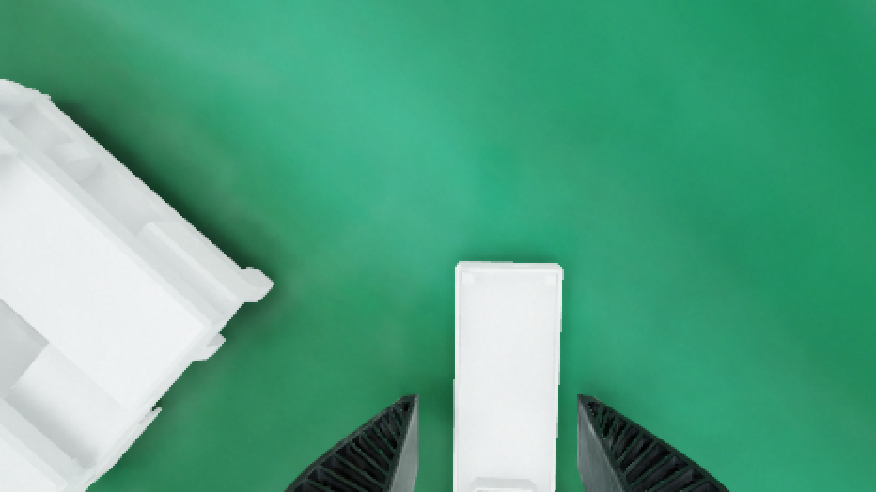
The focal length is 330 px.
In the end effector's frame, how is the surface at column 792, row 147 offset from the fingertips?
99 mm right, 95 mm up and 9 mm forward
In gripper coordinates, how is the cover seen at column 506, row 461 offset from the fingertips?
1 mm left, 24 mm down and 10 mm forward
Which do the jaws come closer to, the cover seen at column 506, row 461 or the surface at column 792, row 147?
the cover seen at column 506, row 461
